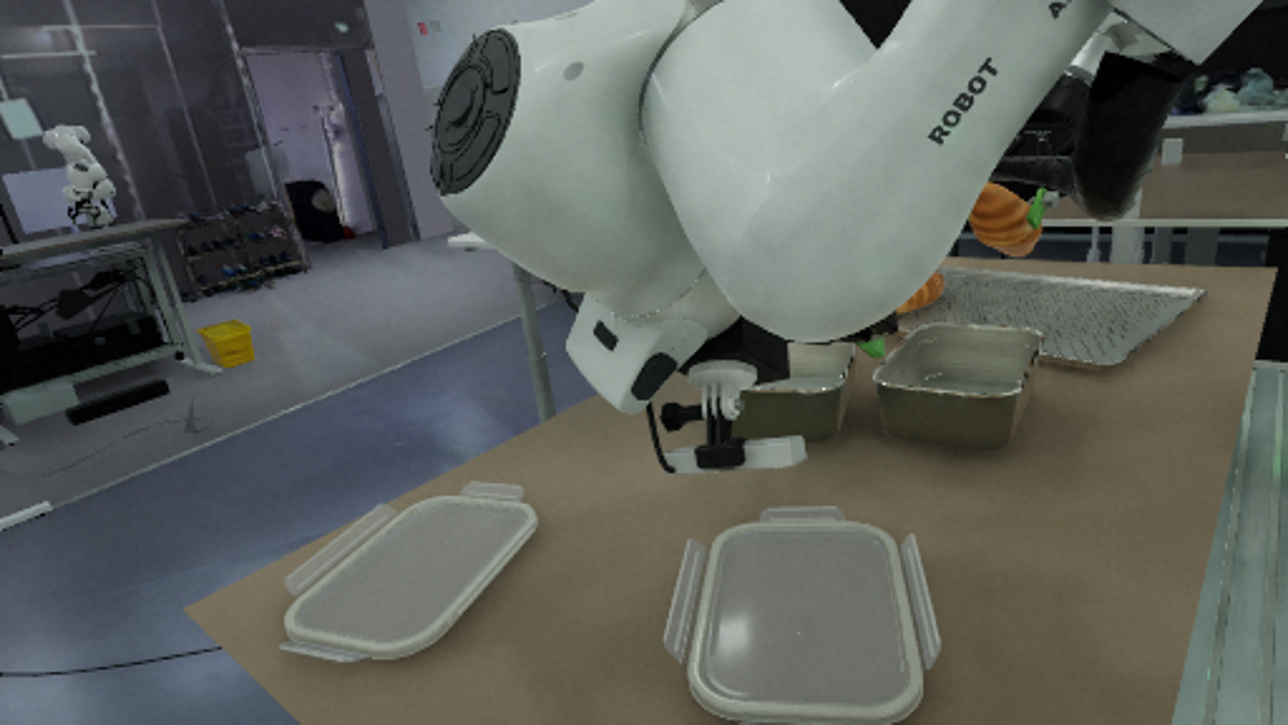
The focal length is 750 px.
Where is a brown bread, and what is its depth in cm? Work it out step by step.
Position in the image: (1012, 235)
Endpoints: (993, 247), (1018, 197)
Apparent size = √((1018 − 993)² + (247 − 197)²) = 56 px
Physical size ≈ 6.3 cm
Depth = focal length × physical size ÷ apparent size = 750 × 6.3 ÷ 56 = 84.4 cm
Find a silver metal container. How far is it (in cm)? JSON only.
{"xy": [967, 383], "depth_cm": 79.6}
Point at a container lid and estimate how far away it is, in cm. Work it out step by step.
Position in the image: (391, 560)
Endpoints: (302, 654), (518, 486)
Apparent size = √((518 − 302)² + (654 − 486)²) = 274 px
Physical size ≈ 22.5 cm
Depth = focal length × physical size ÷ apparent size = 750 × 22.5 ÷ 274 = 61.6 cm
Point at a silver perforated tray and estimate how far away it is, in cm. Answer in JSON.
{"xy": [1176, 305], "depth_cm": 93.6}
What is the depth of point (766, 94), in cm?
24.4
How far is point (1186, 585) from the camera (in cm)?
47.2
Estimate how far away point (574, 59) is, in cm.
28.2
